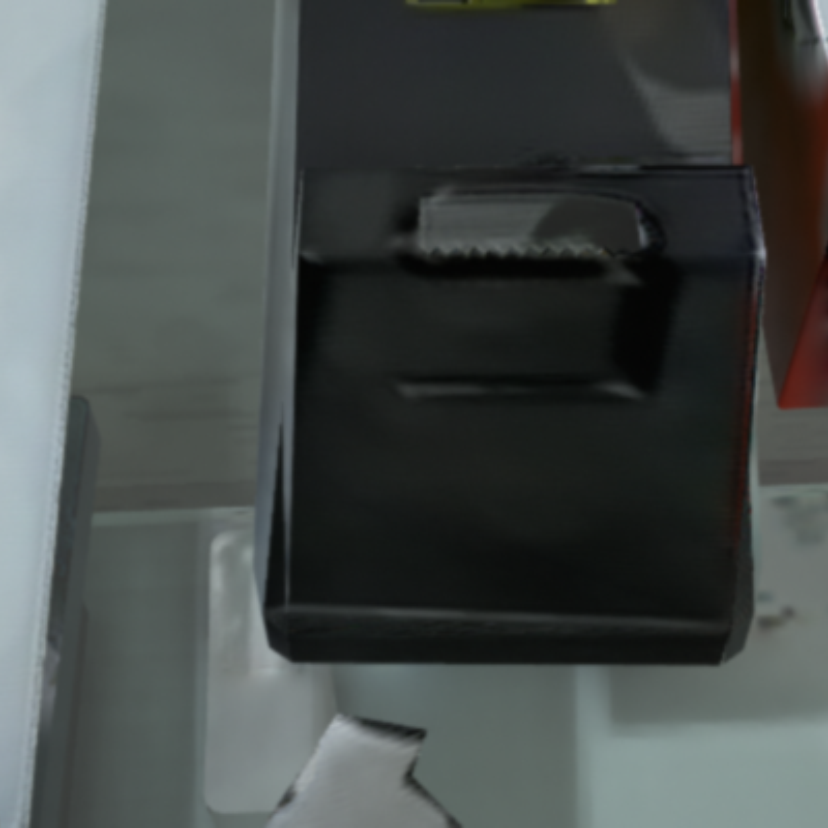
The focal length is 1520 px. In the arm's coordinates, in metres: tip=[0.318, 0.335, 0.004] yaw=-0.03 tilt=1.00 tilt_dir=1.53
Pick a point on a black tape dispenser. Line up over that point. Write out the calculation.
Black tape dispenser: at (528, 241)
Spot straight below the gripper: below the image
Error right in the image ≈ 0.002 m
Error up in the image ≈ 0.048 m
Image right, in the arm's axes = (cos(yaw), sin(yaw)) = (cos(-0.03), sin(-0.03)) = (1.000, -0.030)
Image up, in the arm's axes = (-sin(yaw), cos(yaw)) = (0.030, 1.000)
Move = error right · image right + error up · image up = 0.002 · (1.000, -0.030) + 0.048 · (0.030, 1.000) = (0.003, 0.048) m
New position = tip + move = (0.318, 0.335) + (0.003, 0.048) = (0.321, 0.383) m
Length of the move = √(0.003² + 0.048²) = 0.048 m
Lined up before moving (within 0.02 m)? 0.048 ≥ 0.02, so no
